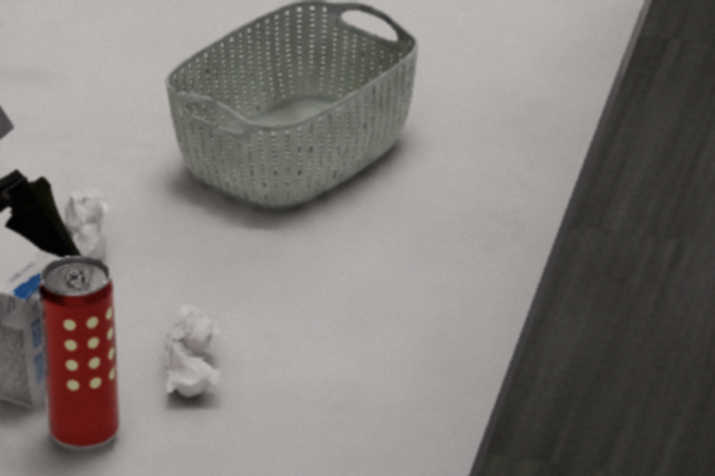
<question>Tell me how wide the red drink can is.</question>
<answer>6 cm.</answer>
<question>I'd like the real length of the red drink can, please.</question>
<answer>15 cm.</answer>
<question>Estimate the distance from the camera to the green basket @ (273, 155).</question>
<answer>311 cm.</answer>
